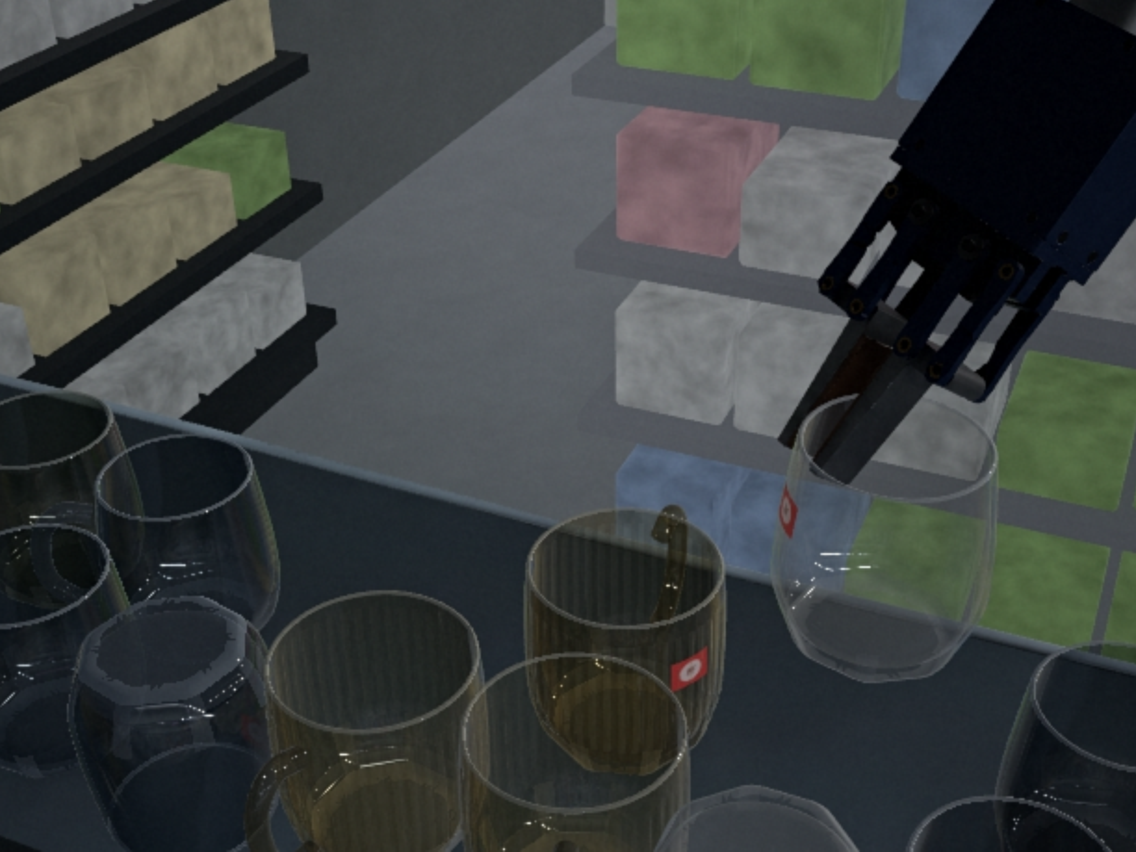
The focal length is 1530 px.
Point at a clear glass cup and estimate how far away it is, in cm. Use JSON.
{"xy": [912, 550], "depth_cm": 55.2}
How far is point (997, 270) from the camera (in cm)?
55.2
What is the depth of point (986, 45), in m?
0.573
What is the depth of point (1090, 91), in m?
0.538
